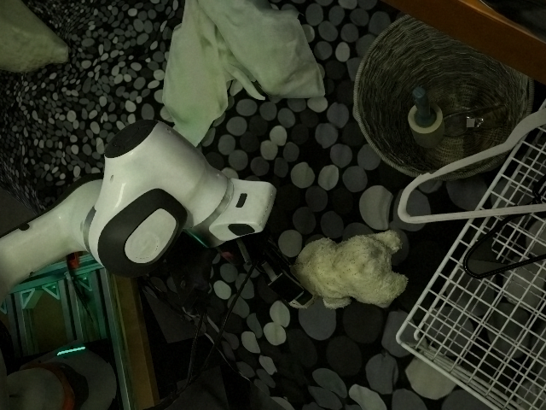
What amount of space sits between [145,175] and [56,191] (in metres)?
0.859

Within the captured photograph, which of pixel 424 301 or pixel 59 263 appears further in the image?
pixel 59 263

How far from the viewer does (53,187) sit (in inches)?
59.45

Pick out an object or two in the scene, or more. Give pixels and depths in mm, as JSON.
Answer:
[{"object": "lint roller", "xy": [426, 134], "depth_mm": 1188}, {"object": "cloth", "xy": [246, 51], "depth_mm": 1310}, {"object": "black clothes hanger", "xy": [480, 261], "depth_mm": 882}, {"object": "cream plush animal", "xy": [341, 261], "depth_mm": 893}, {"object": "wire shelf", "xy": [438, 368], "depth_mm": 872}]

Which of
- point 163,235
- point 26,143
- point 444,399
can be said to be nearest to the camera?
point 163,235

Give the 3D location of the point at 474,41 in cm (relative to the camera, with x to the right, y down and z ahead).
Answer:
(19.5, -15.8, 62.8)

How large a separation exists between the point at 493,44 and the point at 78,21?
1154 mm

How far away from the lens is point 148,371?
4.449 feet

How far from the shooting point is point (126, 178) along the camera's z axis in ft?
2.395

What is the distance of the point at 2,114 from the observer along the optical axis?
1601 millimetres

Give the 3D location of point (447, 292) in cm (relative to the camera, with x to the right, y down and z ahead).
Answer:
(32.6, 16.3, 121.4)

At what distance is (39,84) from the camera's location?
5.008 feet

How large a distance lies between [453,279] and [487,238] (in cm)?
34.7

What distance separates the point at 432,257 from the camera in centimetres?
124.0

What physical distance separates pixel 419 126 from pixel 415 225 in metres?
0.192

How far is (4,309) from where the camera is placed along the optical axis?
1.417 metres

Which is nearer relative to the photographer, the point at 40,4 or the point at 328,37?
the point at 328,37

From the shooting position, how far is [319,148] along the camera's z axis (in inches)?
52.56
